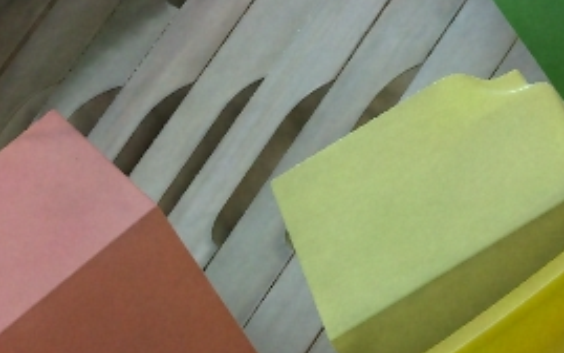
* **estimated depth of the point at (288, 253):** 52 cm
* **front-most of the point at (3, 26), the point at (145, 204):** the point at (145, 204)
* **lens-to-point at (319, 22) distance:** 56 cm
* **3D dist the point at (319, 22) to the point at (145, 204):** 9 cm
* **the point at (177, 93) camera distance:** 57 cm
* **straight-line distance the point at (3, 26) to the point at (288, 253):** 10 cm
